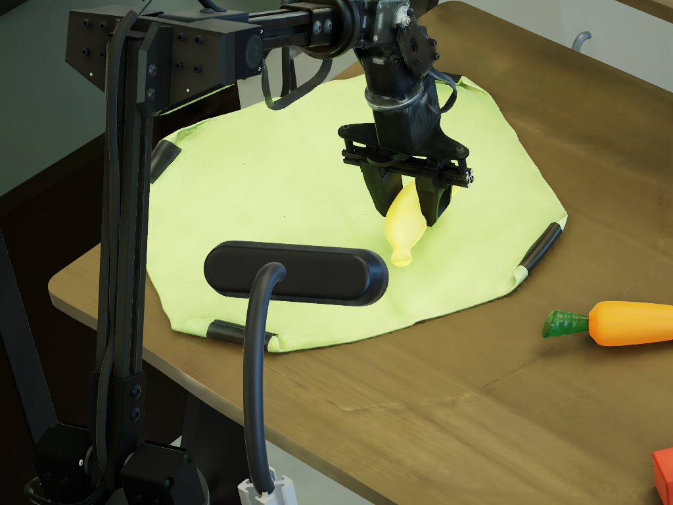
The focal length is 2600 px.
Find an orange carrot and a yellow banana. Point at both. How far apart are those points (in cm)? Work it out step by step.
Orange carrot: pixel (606, 322), depth ≈ 173.4 cm
Yellow banana: pixel (411, 227), depth ≈ 182.4 cm
Difference in the image plane ≈ 14.3 cm
Depth difference = 182.4 − 173.4 = 9.0 cm
Straight-line distance = √(difference in the image plane² + depth difference²) = √(14.3² + 9.0²) = 16.9 cm
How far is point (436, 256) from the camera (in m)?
1.85
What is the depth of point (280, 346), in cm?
180.1
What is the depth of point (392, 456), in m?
1.70
